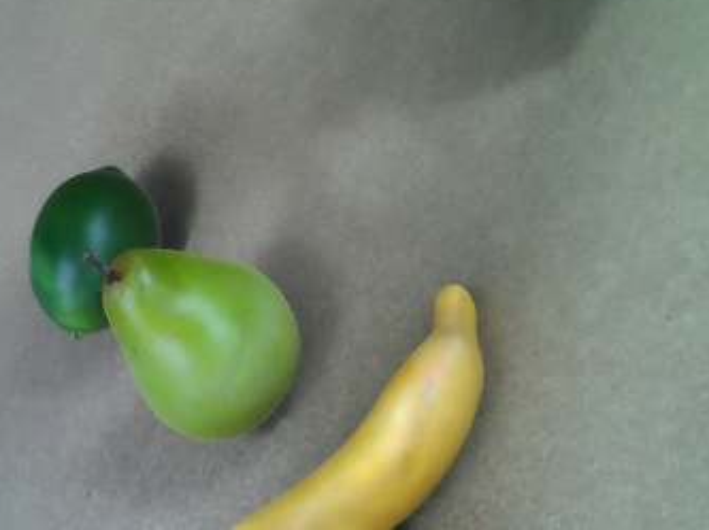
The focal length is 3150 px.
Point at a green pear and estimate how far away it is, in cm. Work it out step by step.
Location: (192, 316)
Endpoints: (170, 249), (251, 429)
Size in the image = √((251 − 170)² + (429 − 249)²) = 197 px
Real size ≈ 8.3 cm
Depth = focal length × real size / size in the image = 3150 × 8.3 / 197 = 132.7 cm
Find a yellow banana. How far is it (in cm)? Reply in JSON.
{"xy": [420, 396], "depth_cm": 122.2}
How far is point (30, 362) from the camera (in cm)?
149.6
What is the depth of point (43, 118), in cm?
158.0
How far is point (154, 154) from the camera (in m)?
1.49
